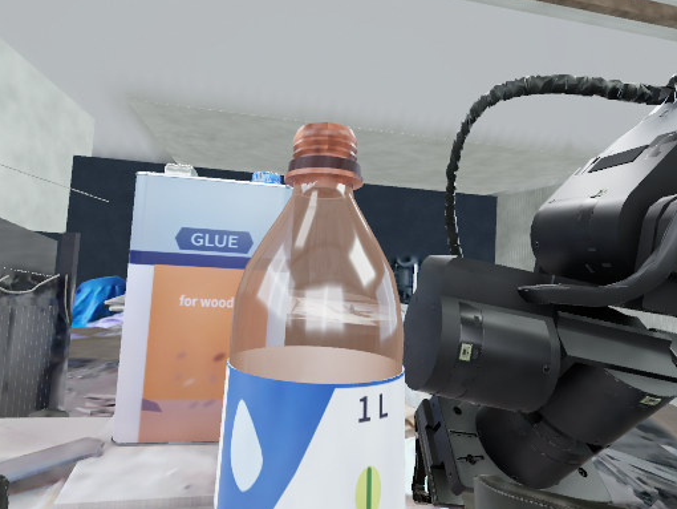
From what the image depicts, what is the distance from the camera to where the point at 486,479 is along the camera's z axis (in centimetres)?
7.8

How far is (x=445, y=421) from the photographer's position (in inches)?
10.61

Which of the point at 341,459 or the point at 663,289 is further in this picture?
the point at 663,289

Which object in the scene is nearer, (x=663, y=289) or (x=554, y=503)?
(x=554, y=503)

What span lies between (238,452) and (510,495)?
89 mm

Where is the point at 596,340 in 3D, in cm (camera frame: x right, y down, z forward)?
(12.2, 4.0, 19.9)

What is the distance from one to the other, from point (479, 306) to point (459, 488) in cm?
12.2

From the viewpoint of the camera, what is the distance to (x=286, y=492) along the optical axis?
0.12 meters

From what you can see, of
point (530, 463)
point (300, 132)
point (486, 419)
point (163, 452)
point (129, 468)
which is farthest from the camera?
point (163, 452)

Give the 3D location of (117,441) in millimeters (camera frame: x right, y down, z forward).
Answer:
(-235, 194, 408)

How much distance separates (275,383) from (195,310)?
1.079 feet

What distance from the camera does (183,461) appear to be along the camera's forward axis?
15.61 inches

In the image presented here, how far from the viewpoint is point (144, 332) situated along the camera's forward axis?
0.41m

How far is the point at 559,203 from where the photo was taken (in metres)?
0.24

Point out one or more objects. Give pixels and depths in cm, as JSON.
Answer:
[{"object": "board", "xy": [185, 488], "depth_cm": 36.3}, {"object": "brown plastic bottle", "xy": [284, 433], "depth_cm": 12.2}]

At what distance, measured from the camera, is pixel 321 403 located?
12.2cm

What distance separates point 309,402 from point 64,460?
38.3 cm

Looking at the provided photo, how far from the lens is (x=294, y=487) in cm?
12.0
